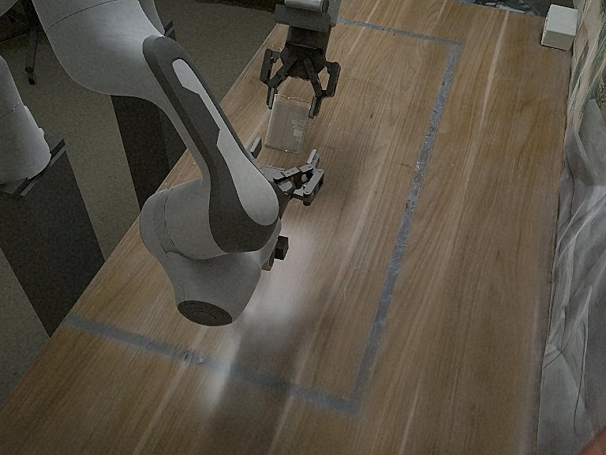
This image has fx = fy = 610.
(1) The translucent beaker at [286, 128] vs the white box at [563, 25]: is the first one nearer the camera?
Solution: yes
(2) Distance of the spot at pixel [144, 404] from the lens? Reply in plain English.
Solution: The depth is 0.891 m.
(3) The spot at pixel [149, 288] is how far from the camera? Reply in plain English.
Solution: I'd say 1.027 m.
